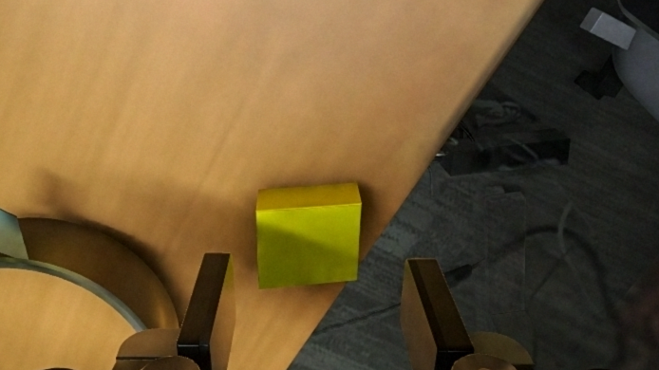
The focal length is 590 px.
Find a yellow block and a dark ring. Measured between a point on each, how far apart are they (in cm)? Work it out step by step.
Yellow block: at (316, 224), depth ≈ 16.5 cm
Dark ring: at (115, 270), depth ≈ 17.1 cm
Gap in the image plane ≈ 6.0 cm
Depth gap = 17.1 − 16.5 = 0.6 cm
Distance = √(gap in the image plane² + depth gap²) = √(6.0² + 0.6²) = 6.0 cm
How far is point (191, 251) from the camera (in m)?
0.186
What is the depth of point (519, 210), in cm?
106.2
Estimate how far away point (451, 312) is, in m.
0.125
